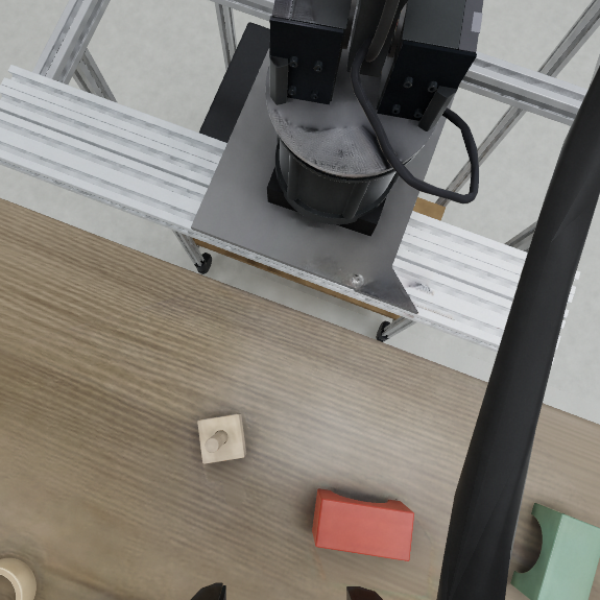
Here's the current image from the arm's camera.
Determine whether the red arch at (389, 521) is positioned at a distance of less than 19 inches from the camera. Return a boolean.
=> True
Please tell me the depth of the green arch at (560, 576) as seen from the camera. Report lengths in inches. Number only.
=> 9.8
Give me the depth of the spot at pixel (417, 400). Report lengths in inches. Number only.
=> 11.9
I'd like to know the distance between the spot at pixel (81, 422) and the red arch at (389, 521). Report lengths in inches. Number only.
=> 9.0
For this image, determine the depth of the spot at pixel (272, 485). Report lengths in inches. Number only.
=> 11.1
